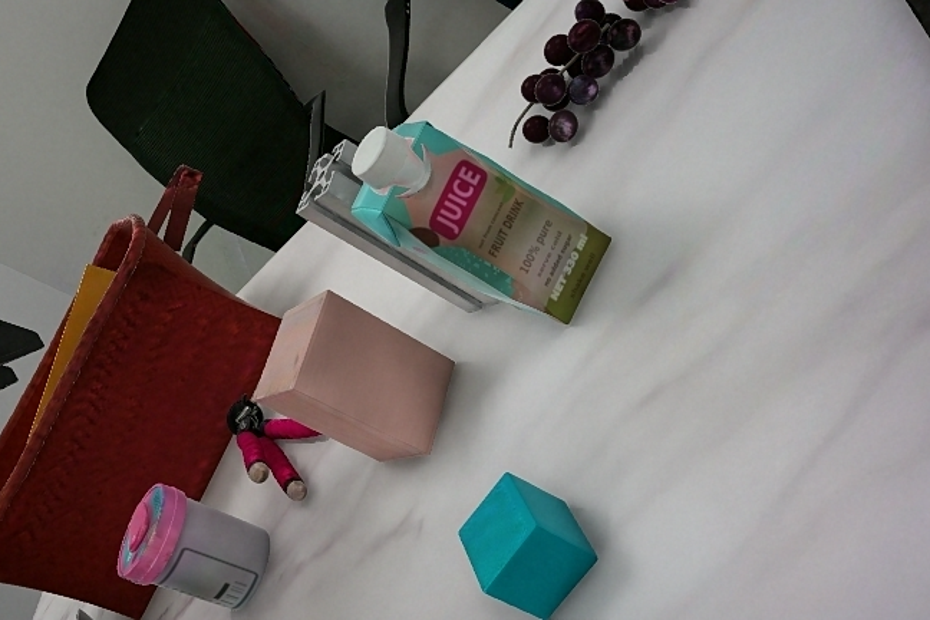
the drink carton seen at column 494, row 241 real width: 0.066 meters
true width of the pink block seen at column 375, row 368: 0.113 meters
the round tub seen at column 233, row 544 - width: 0.072 meters
